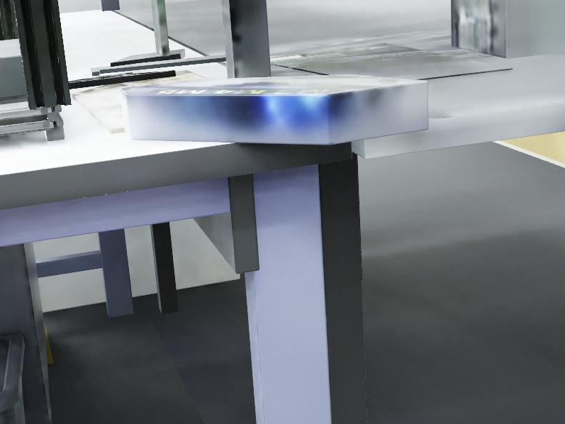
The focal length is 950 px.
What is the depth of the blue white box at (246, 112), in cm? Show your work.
True span ~ 28.7 cm
Edge pixels: (123, 117), (428, 106)
Span in the image = sqrt((428 - 123)**2 + (117 - 106)**2) = 305 px
Depth = focal length * true span / span in the image = 950 * 28.7 / 305 = 89.4 cm
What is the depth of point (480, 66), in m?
1.18
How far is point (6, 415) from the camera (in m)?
1.76
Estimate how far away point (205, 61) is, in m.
1.41
